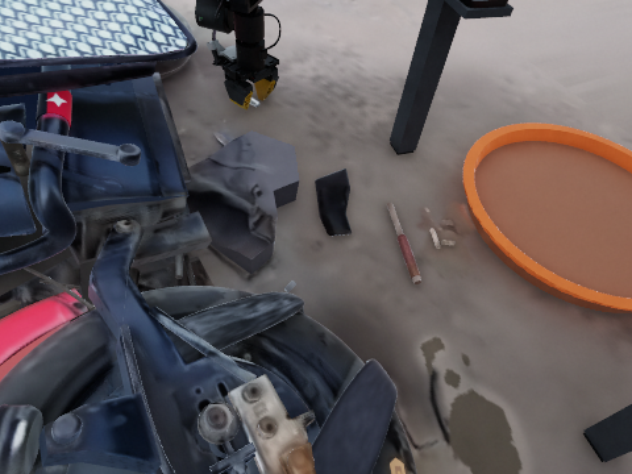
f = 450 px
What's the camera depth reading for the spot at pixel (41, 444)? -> 29.0 centimeters
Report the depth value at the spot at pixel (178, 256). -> 56.9 centimeters
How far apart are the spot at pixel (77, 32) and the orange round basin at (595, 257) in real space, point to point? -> 84.1 centimeters
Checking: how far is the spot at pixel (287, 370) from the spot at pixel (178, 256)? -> 21.5 centimeters
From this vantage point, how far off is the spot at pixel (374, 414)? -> 42.1 centimeters
